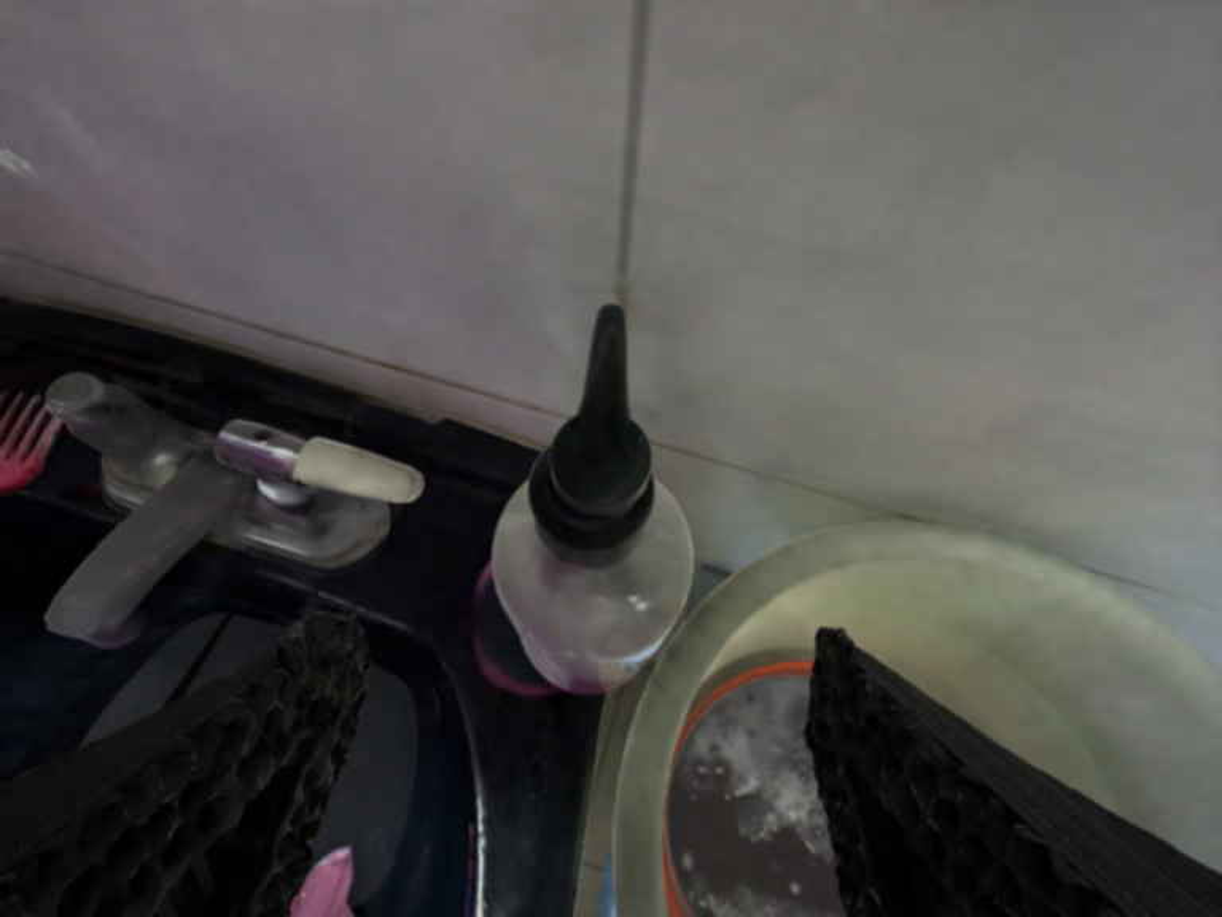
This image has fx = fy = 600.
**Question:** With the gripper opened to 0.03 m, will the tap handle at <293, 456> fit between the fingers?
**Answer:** Yes.

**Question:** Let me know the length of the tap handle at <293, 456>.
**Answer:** Approximately 0.084 m.

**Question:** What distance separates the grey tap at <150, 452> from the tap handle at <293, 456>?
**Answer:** Approximately 0.118 m.

